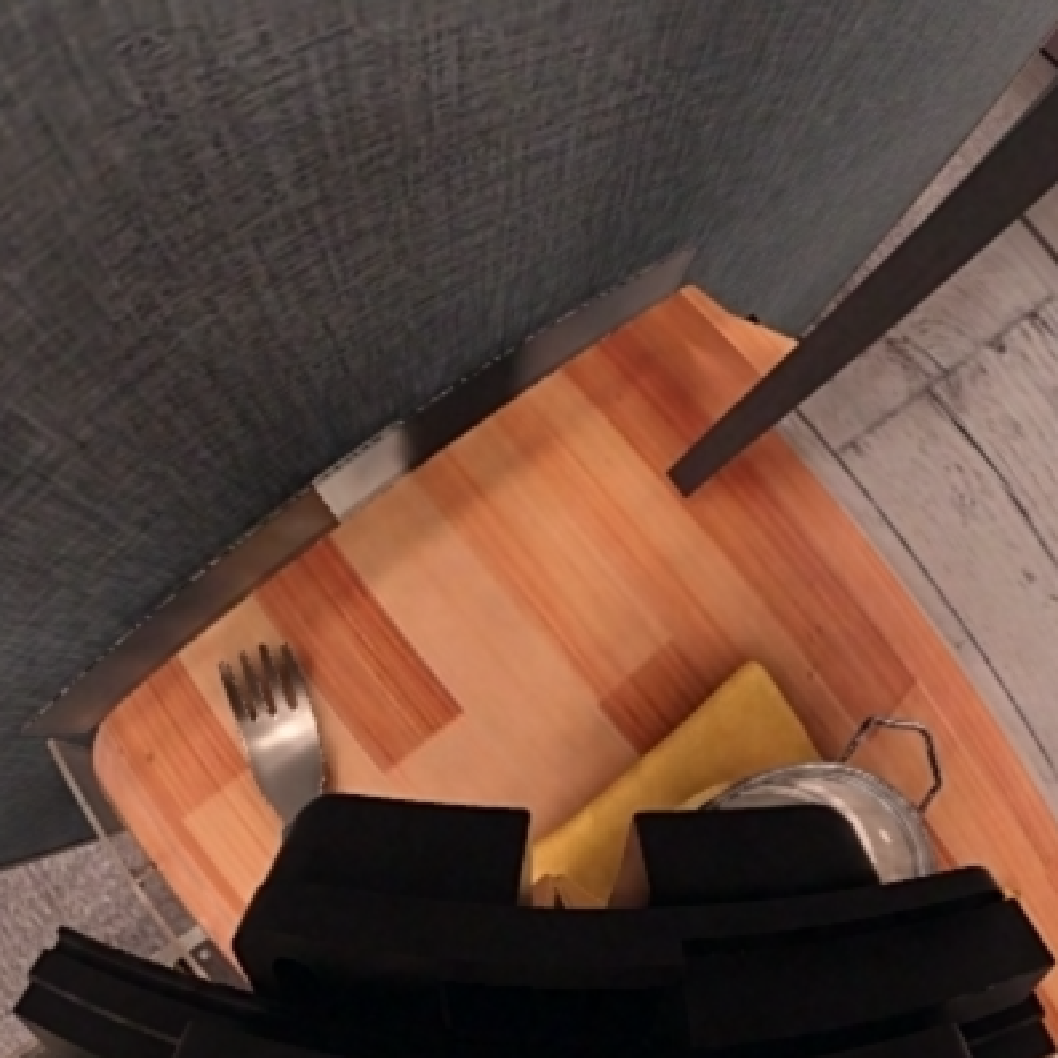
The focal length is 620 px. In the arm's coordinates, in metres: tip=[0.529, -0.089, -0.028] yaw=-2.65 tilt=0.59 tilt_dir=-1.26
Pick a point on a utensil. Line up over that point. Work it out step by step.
Utensil: pixel (278, 760)
Spot straight below the gripper: (547, 875)
Error right in the picture: about -0.078 m
Error up in the picture: about 0.027 m
Picture right, in the arm's axes = (cos(yaw), sin(yaw)) = (cos(-2.65), sin(-2.65)) = (-0.882, -0.472)
Picture up, in the arm's axes = (-sin(yaw), cos(yaw)) = (0.472, -0.882)
Move = error right * picture right + error up * picture up = -0.078 * (-0.882, -0.472) + 0.027 * (0.472, -0.882) = (0.082, 0.013) m
Target = tip + move = (0.529, -0.089) + (0.082, 0.013) = (0.611, -0.076) m
Distance to move = sqrt(0.082^2 + 0.013^2) = 0.083 m
Lined up already (within 0.02 m)? 0.083 >= 0.02, so no
